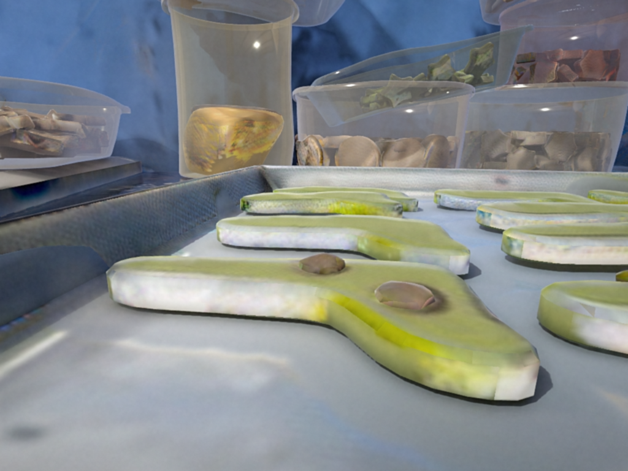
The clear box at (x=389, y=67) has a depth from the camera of 11.0 inches.
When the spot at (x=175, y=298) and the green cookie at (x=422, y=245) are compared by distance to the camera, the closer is the spot at (x=175, y=298).
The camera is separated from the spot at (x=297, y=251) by 4.1 inches.
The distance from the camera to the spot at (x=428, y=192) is 8.1 inches.
